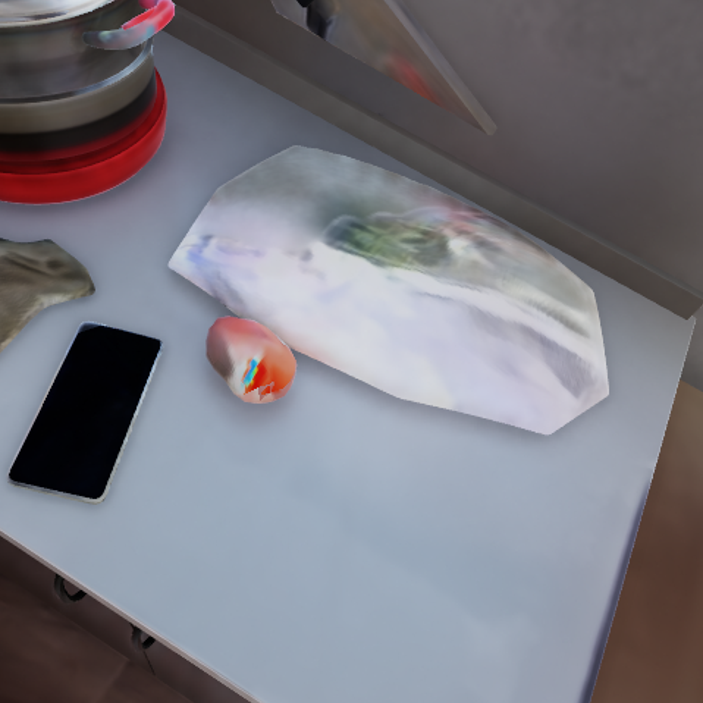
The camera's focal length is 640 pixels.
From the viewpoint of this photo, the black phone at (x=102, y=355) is 57 centimeters away.
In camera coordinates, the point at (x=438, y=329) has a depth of 61 centimeters.
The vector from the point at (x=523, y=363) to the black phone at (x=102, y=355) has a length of 39 centimeters.
